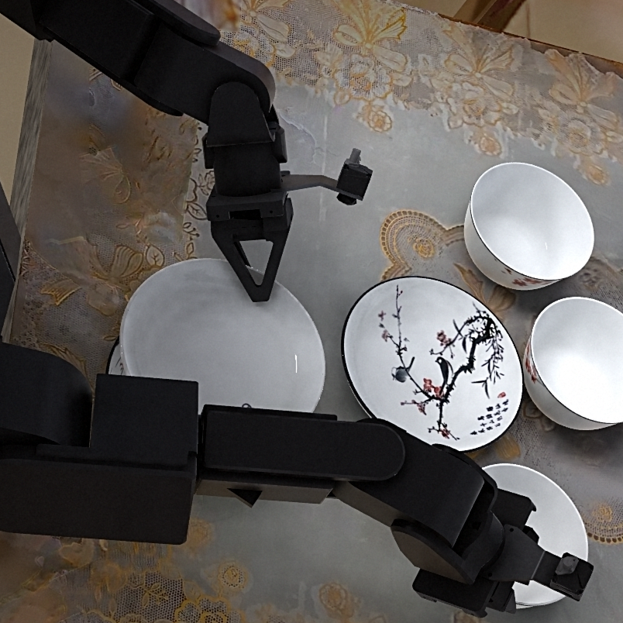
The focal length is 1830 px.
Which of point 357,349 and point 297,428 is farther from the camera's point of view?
point 357,349

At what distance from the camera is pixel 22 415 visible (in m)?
1.298

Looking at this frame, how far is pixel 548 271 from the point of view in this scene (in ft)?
5.876

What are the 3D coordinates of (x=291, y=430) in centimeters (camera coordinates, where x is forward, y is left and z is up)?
(134.0, 1.5, -8.7)

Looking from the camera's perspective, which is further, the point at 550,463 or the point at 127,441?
the point at 550,463

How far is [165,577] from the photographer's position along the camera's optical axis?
1.507 meters

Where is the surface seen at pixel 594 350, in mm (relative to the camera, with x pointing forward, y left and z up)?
(1760, -272, -38)

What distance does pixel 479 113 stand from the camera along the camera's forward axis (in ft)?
6.172

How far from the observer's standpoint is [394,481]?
4.436 feet

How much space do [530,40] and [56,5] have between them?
0.604 m

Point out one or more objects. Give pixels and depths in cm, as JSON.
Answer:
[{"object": "white plate", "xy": [460, 391], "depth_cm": 169.4}, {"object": "white bowl", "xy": [528, 214], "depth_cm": 181.5}]

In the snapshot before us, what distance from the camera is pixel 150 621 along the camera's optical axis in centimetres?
148.4

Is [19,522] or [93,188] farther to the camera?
[93,188]

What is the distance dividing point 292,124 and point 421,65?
17.9 cm

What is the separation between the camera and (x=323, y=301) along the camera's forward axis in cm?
169.8

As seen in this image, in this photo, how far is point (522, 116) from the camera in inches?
74.83

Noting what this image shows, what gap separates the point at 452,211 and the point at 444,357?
0.174 m

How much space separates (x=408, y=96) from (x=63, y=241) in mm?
424
